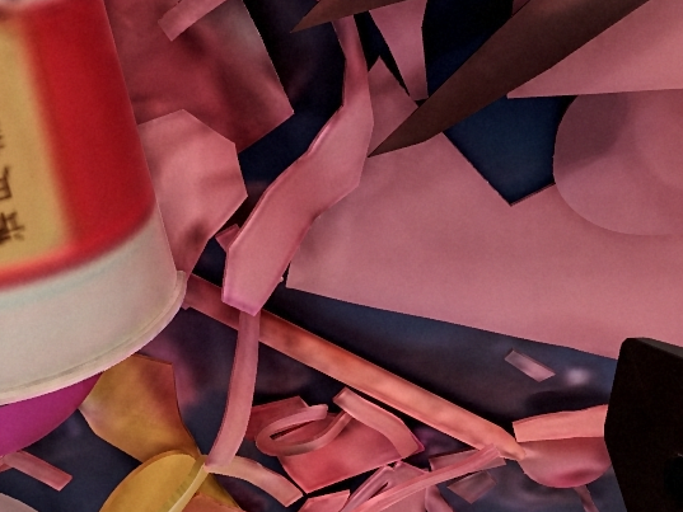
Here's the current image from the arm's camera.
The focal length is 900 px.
Tell me how far into the scene the yellow curved shell at 162,492 sits, measured from the camera. Use inches. Leave out the unit.

10.2

Tell me how far into the scene pixel 481,183 sits, measured from the camera. Use inches. Leave out the unit.

8.5

Tell me how far into the scene the pink stick at 349,366 sits, measured from the camera. Use inches. Leave out the unit.

9.4

